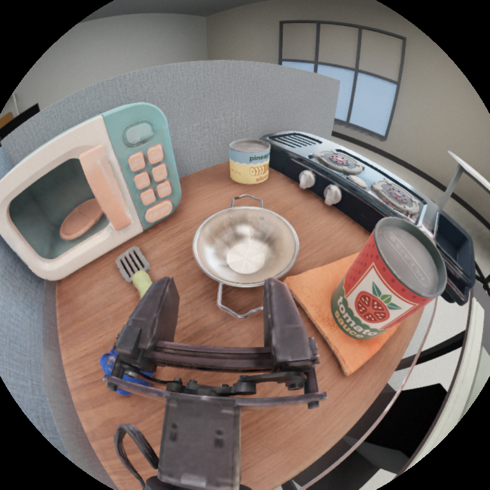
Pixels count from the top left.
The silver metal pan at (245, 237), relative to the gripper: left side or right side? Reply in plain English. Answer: That's right.
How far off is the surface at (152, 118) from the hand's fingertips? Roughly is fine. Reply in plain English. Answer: Something like 0.17 m.
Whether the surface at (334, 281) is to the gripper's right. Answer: yes
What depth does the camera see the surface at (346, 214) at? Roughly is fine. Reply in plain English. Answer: Maybe 0.24 m.
